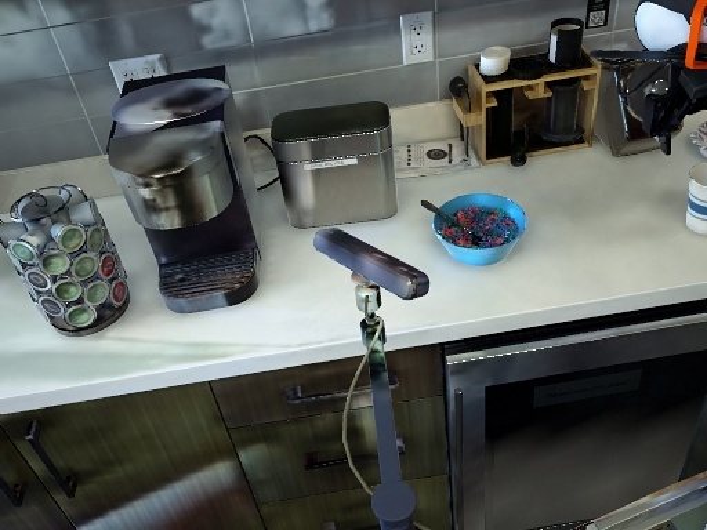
The 3D distance between the pod coffee machine at (189, 148) and the steel container at (308, 152) comes to 28 centimetres.
In this image, the depth of the drawer at (297, 450) is roughly 142 centimetres.
Ranking the pod coffee machine at (189, 148) and the steel container at (308, 152) by depth, the farther comes out as the steel container.
Ranking the point at (3, 189) and the point at (160, 387) by depth, the farther comes out as the point at (3, 189).
The z-distance from the camera to the point at (435, 522) is 166 centimetres.
The distance between the lens and the point at (62, 490) is 142 centimetres.
The distance from the camera to the point at (486, 202) comes out to 139 centimetres.
